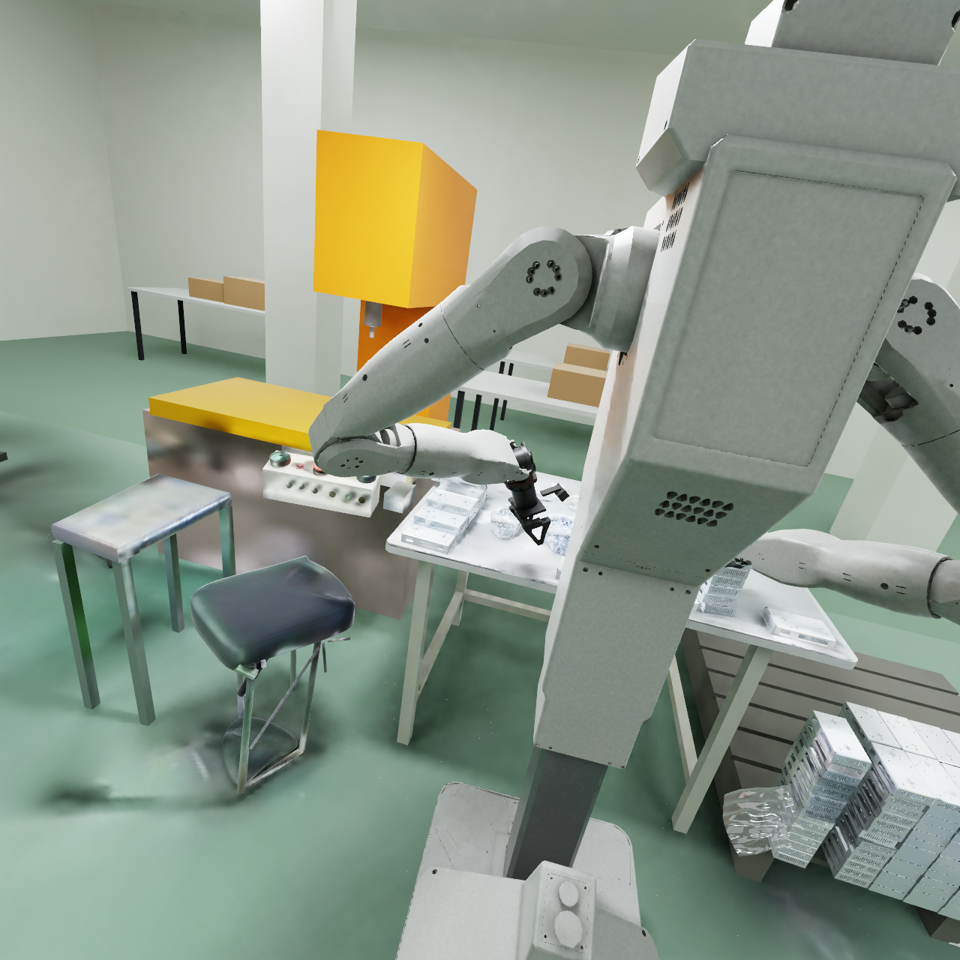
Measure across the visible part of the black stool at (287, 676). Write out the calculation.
Real size ≈ 59.5 cm
Edges: (263, 567), (304, 749)
Apparent size = √((304 - 263)² + (749 - 567)²) = 187 px
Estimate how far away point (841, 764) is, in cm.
118.6
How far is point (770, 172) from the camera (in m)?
0.395
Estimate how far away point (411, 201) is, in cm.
159.7
